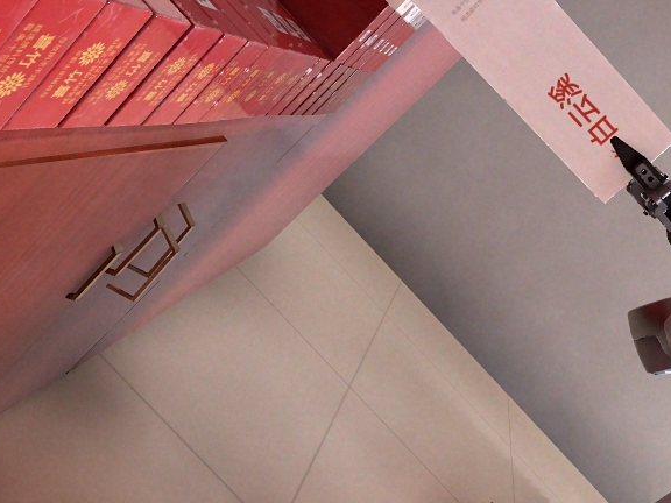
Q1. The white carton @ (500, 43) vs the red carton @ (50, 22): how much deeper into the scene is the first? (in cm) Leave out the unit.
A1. 30.5

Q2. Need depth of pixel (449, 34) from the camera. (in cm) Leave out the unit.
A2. 62.5

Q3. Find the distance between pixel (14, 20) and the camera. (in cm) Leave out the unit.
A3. 29.8

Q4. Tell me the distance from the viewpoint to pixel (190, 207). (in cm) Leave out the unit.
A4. 93.5

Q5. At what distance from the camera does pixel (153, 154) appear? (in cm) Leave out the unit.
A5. 59.6

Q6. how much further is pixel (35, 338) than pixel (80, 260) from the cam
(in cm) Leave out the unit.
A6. 13.1

